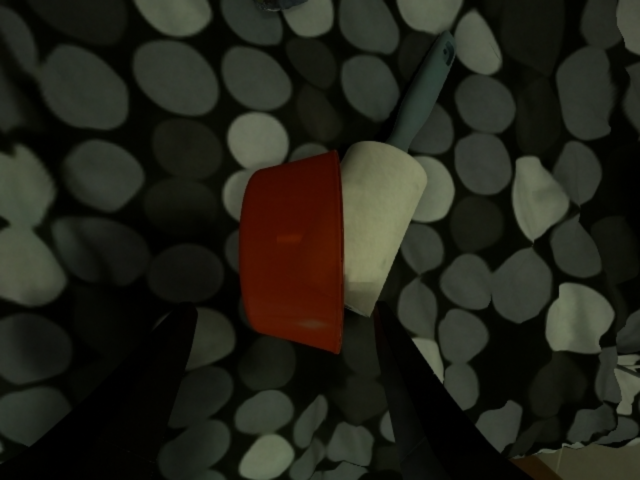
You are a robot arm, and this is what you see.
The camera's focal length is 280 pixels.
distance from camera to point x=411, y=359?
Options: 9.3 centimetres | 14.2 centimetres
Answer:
9.3 centimetres
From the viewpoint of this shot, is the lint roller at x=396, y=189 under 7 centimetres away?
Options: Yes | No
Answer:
No
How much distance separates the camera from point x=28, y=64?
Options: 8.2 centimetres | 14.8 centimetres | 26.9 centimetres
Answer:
14.8 centimetres
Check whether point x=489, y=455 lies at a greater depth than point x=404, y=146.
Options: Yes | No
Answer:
No
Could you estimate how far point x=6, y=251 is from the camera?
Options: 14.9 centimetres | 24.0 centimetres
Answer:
14.9 centimetres
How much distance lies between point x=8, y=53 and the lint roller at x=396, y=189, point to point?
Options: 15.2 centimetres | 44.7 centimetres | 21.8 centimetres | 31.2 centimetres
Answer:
21.8 centimetres
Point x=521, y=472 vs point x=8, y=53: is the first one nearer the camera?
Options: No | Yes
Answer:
Yes
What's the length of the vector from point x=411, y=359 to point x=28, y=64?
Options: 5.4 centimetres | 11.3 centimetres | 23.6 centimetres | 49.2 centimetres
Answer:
23.6 centimetres
